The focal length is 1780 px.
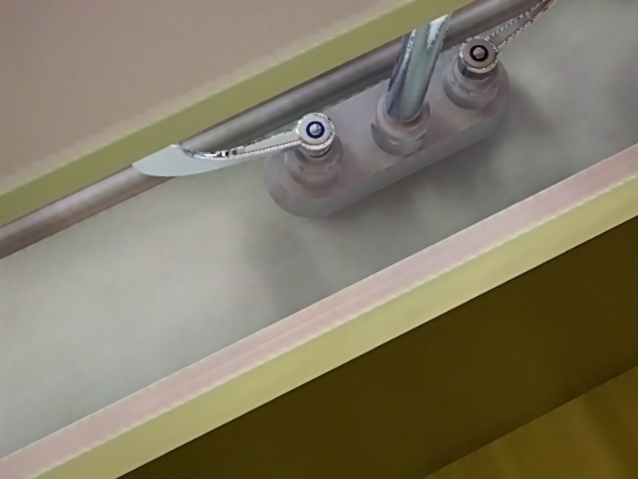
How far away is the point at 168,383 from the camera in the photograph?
871 mm

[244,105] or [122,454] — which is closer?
[244,105]

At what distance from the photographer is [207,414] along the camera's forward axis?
925 mm

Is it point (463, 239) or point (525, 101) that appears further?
point (525, 101)

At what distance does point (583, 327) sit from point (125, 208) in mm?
486

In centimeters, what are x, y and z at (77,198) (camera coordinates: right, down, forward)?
(-13.6, -2.3, 100.0)

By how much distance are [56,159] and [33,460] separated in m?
0.400

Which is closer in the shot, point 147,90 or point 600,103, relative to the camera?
point 147,90

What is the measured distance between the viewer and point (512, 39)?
0.985m

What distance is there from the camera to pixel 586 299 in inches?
48.75

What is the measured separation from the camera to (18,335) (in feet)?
3.211

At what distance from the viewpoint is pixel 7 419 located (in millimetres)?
965

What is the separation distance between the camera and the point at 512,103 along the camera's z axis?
1.039 metres

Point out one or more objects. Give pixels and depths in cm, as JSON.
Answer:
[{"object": "faucet spout", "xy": [422, 41], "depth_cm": 86.4}, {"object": "faucet handle", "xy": [172, 160], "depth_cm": 92.4}]

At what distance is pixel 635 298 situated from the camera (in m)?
1.367

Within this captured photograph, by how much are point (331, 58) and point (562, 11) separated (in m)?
0.569

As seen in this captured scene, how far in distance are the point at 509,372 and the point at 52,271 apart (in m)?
0.508

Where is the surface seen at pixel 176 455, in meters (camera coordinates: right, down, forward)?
(-0.079, 0.120, 0.988)
